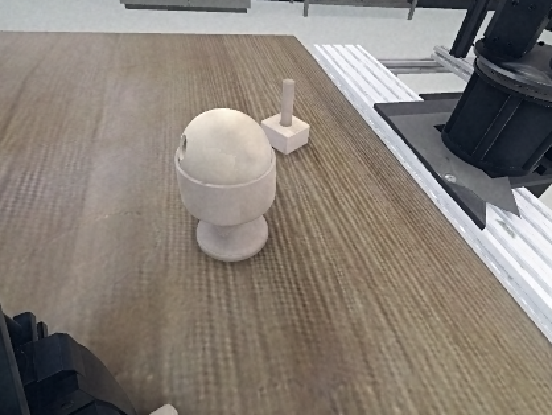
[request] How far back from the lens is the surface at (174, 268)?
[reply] around 16.8 centimeters
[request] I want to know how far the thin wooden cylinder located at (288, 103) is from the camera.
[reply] around 23.2 centimeters
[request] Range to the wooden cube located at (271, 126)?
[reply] around 24.3 centimeters
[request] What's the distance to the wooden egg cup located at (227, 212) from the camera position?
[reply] around 14.0 centimeters
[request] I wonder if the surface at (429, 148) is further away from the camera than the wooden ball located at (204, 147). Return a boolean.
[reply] true
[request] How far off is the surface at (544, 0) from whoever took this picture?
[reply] around 20.1 centimeters
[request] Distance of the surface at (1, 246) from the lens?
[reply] around 17.5 centimeters
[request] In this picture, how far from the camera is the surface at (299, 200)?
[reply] around 21.1 centimeters
